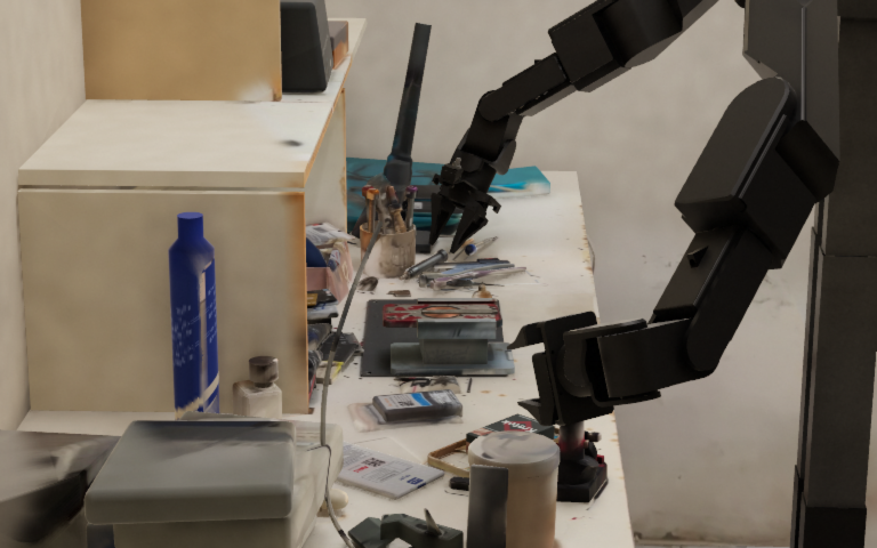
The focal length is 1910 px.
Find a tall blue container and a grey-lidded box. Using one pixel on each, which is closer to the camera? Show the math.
Tall blue container: pixel (202, 378), depth: about 226.8 cm
Grey-lidded box: pixel (158, 453), depth: about 185.2 cm
Comparison: 185.2 < 226.8
Closer: grey-lidded box
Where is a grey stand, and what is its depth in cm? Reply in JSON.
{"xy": [466, 340], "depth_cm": 250.1}
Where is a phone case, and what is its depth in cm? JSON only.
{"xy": [443, 451], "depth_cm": 223.8}
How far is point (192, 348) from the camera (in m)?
2.254
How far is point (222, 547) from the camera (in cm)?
182.5
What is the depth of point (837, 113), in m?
1.941
